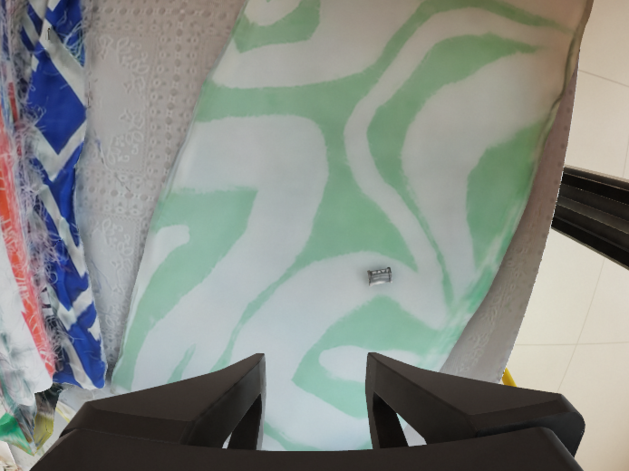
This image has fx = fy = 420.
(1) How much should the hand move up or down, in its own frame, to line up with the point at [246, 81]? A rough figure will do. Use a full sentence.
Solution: In the gripper frame, the vertical correction needed to align with the point at [246, 81] is 10 cm up.
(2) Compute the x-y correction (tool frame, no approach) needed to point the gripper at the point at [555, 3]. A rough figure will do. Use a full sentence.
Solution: You point straight at the point at [555, 3] after moving 16 cm to the right and 17 cm up.
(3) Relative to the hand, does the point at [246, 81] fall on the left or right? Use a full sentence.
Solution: To line up with the point at [246, 81], the gripper must shift left.
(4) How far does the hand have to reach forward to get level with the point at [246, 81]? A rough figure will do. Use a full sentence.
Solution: The forward distance from the fingertips along the approach axis to the point at [246, 81] is 14 cm.
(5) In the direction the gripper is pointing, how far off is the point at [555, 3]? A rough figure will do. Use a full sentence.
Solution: Looking down the gripper's axis, the fingertips are behind the point at [555, 3] by 12 cm.
